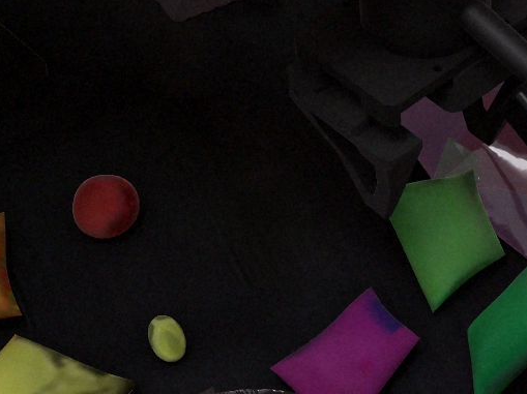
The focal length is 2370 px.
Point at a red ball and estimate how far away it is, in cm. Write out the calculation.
Position in the image: (96, 200)
Opposite edges: (72, 206), (139, 206)
Apparent span = 139 - 72 = 67 px
True span: about 3.3 cm
Distance from the camera = focal length * true span / apparent span = 2370 * 3.3 / 67 = 116.7 cm
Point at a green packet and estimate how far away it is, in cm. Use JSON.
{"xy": [510, 325], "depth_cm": 106.8}
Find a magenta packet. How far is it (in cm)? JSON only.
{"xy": [375, 357], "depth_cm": 109.0}
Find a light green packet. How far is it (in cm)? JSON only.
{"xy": [464, 231], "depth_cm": 112.8}
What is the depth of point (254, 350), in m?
1.12
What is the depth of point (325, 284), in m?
1.15
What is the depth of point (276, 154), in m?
1.21
